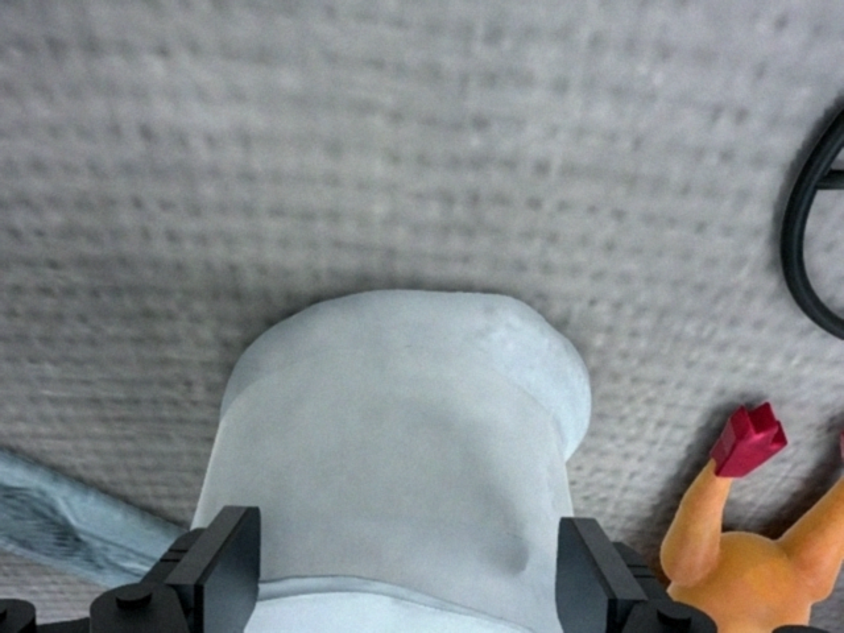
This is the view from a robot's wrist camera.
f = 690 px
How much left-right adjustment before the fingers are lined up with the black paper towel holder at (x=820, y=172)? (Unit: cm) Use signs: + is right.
+10.3
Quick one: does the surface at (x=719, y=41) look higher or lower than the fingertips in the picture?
higher
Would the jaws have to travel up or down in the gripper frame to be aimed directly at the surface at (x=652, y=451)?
down
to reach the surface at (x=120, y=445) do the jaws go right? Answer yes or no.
no
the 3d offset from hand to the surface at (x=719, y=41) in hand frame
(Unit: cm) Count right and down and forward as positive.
[+7.0, -11.2, +2.1]
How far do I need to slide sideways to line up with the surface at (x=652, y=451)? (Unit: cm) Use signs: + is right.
+9.3
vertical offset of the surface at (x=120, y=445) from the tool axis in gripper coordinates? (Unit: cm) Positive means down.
+1.4
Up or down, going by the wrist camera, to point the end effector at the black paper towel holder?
up
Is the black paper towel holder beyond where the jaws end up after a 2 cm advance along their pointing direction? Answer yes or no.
yes
